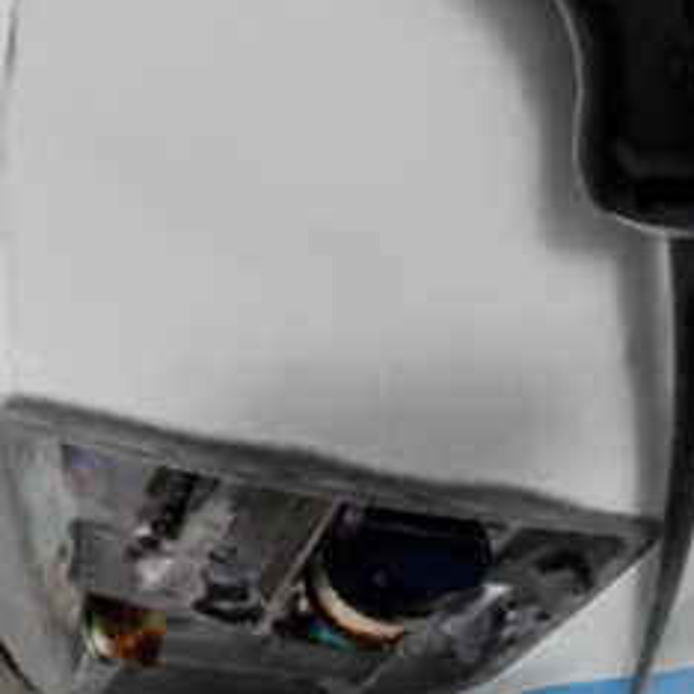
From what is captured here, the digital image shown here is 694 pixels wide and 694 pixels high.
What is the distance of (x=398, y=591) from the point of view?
0.07 metres

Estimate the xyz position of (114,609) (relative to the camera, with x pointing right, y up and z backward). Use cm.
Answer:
(-4.0, -4.6, -8.0)

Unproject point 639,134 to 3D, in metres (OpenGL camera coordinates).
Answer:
(0.017, 0.012, -0.027)

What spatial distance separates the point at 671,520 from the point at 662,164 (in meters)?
0.05

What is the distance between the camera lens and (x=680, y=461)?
0.05m

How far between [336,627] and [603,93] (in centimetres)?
7.7

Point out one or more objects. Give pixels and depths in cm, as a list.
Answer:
- orange bobbin (131,633): 7.9 cm

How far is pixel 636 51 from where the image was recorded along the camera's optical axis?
24 millimetres

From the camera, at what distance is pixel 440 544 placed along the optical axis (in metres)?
0.07

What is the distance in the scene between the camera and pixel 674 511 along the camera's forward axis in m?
0.06

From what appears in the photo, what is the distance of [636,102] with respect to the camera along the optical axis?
0.086ft

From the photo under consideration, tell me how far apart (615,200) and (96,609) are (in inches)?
3.76

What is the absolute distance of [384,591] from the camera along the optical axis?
2.69 inches

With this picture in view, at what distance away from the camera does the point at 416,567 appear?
0.07 metres
